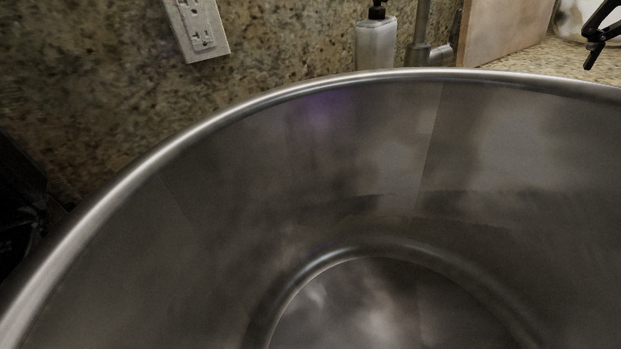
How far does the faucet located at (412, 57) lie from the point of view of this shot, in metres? Around 0.532 metres
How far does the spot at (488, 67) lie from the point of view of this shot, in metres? Around 0.664 metres
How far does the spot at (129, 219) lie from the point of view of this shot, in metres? Around 0.079 metres
